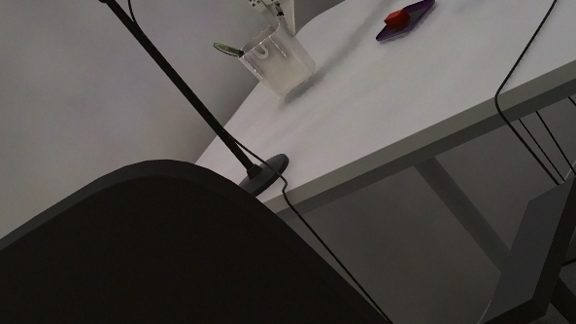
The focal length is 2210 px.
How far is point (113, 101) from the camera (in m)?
3.848
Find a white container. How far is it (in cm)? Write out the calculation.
Location: (293, 66)
Edge pixels: (257, 35), (297, 86)
Size in pixels = √((297 − 257)² + (86 − 35)²) = 65 px
Real size ≈ 11.6 cm
Distance from the camera = focal length × real size / size in pixels = 2210 × 11.6 / 65 = 394.4 cm
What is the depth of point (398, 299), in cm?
415.2
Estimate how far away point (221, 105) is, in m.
4.011
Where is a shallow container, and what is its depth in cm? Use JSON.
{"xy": [425, 6], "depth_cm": 364.2}
